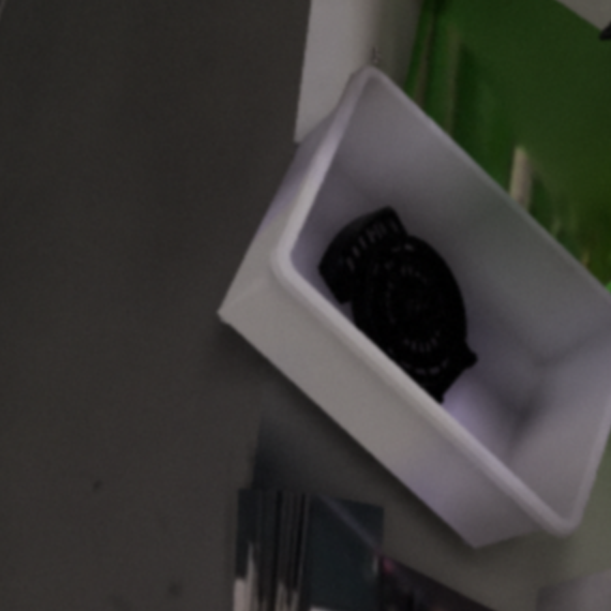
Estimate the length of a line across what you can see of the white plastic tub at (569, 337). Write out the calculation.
Physical span: about 31.0 cm
Edges: (283, 179), (597, 468)
Apparent span = sqrt((597 - 283)^2 + (468 - 179)^2) = 427 px
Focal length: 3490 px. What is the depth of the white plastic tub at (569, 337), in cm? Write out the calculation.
Depth = focal length * physical span / apparent span = 3490 * 31.0 / 427 = 253.4 cm
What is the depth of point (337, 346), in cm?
243.3
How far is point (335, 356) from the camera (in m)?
2.442
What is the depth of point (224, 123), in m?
2.674
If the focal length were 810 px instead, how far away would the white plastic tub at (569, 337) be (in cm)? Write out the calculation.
Depth = focal length * physical span / apparent span = 810 * 31.0 / 427 = 58.8 cm
